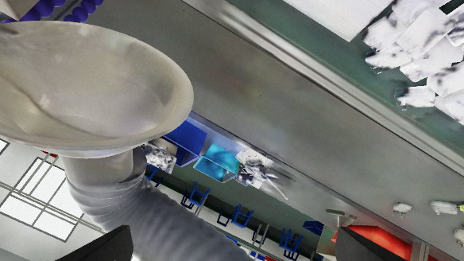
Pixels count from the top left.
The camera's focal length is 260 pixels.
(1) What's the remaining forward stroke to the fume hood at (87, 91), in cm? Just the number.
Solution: 18.3
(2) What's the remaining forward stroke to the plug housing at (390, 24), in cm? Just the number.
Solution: 30.5
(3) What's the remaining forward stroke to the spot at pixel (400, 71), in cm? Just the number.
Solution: 35.6
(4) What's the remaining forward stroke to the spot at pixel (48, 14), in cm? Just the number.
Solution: 23.5
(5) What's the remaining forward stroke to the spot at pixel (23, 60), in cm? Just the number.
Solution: 15.8
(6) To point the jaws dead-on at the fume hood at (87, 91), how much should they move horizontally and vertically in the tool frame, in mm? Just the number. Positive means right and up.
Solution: (-155, 29)
